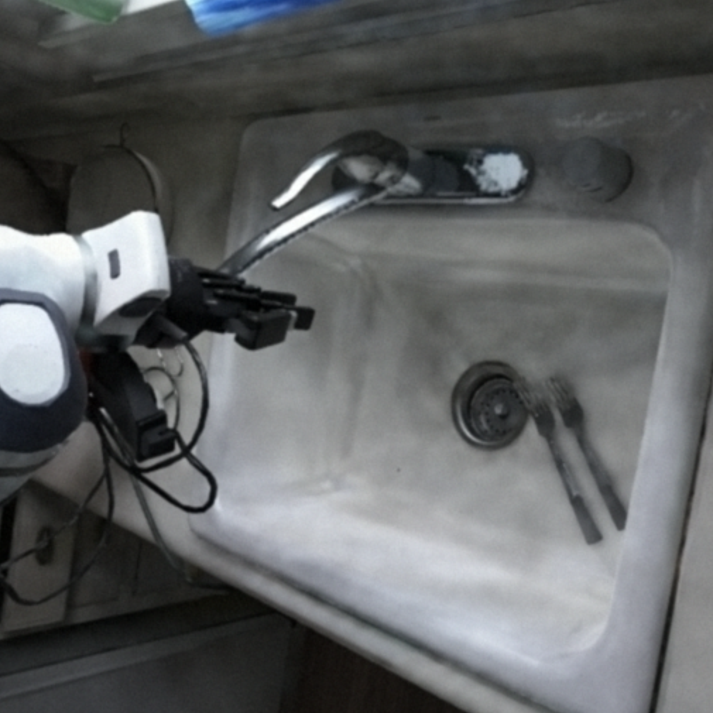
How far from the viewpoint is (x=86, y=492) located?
122.6cm

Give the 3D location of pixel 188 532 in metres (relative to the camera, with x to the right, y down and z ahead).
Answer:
(-0.228, 0.240, 1.047)

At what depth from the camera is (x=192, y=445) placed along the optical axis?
1.827 feet

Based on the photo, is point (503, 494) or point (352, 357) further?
point (352, 357)

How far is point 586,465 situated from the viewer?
873 millimetres

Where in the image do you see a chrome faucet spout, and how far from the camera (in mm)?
[244,259], 786 mm

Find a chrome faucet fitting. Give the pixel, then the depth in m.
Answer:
(366, 164), 0.722 m

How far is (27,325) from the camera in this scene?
1.616 feet

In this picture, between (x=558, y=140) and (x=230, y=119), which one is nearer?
(x=558, y=140)

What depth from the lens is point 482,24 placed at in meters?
0.68

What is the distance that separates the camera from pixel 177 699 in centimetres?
174.1

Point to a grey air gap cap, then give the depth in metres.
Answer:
(593, 167), 0.631 metres

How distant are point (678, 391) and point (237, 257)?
17.14 inches

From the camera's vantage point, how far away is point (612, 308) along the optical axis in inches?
34.11

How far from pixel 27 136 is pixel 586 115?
1.13 metres

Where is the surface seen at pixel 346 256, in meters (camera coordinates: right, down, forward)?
(-0.014, -0.139, 1.081)

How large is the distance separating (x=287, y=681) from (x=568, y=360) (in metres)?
1.52

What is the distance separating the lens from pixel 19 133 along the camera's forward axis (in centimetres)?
146.8

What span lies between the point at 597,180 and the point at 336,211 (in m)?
0.26

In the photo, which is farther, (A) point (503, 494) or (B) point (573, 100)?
(A) point (503, 494)
